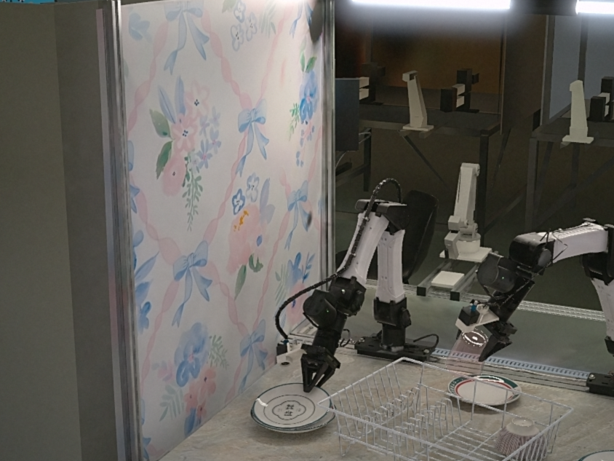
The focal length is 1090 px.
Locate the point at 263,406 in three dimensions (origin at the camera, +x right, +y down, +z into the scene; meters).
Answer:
(-0.098, 0.400, 2.487)

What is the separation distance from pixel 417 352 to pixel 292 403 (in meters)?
0.450

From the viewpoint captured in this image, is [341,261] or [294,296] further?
[341,261]

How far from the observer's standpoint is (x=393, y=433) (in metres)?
2.180

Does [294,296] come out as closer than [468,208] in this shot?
Yes

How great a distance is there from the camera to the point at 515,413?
8.240ft

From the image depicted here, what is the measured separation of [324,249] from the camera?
10.243ft

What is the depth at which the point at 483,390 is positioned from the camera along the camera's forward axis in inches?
103.06

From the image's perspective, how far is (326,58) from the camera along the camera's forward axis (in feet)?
9.761

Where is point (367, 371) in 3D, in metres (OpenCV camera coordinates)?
(0.152, 0.358, 2.750)

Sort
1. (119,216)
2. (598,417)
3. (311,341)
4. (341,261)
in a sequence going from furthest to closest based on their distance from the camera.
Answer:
(341,261), (311,341), (598,417), (119,216)

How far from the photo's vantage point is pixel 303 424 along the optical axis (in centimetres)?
240.5

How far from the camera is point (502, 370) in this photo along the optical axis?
9.033 feet

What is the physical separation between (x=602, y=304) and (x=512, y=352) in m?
0.421

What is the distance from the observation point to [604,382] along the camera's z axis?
2.615 meters

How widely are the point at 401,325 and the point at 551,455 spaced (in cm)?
60.3

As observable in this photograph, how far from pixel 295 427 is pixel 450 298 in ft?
3.301

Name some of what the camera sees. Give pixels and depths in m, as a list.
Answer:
- pink clear glass (457, 360): 2.327 m
- white wire dish rack (380, 427): 2.191 m
- white plate (270, 403): 2.498 m
